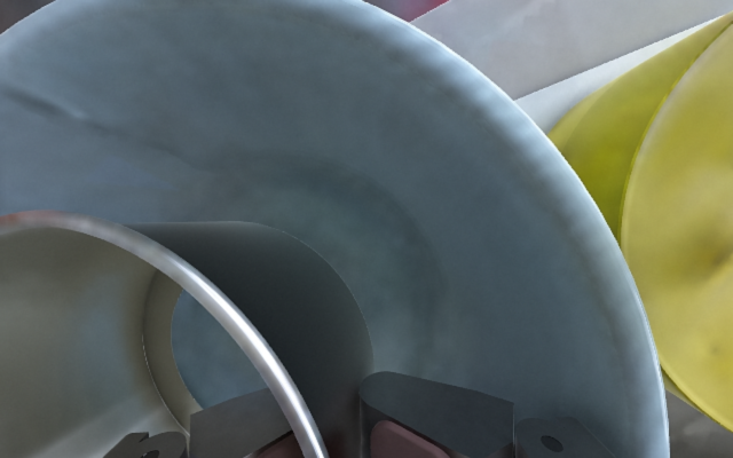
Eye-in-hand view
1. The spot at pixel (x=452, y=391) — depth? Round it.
4 inches
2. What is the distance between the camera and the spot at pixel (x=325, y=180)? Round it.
7 inches
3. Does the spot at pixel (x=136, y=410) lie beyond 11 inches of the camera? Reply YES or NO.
NO
